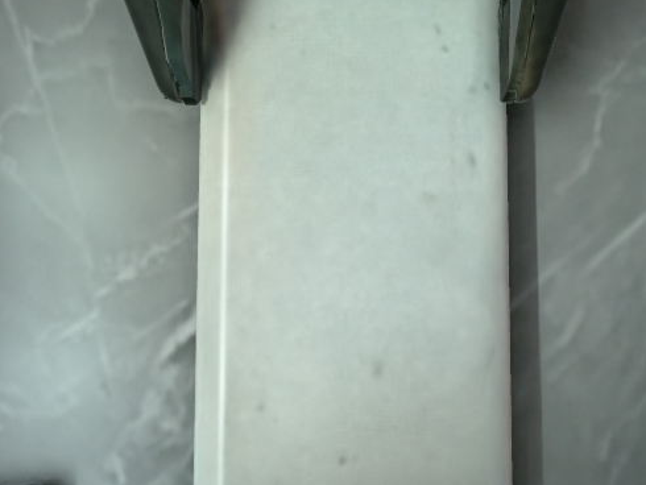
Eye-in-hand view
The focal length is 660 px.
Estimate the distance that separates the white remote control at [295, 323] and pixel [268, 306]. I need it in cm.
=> About 0.5cm apart.
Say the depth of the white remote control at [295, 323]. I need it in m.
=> 0.108m from the camera.
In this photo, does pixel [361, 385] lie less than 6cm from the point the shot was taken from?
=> nope
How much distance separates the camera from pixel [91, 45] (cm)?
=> Estimated at 13.2cm.
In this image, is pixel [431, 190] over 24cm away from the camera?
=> nope
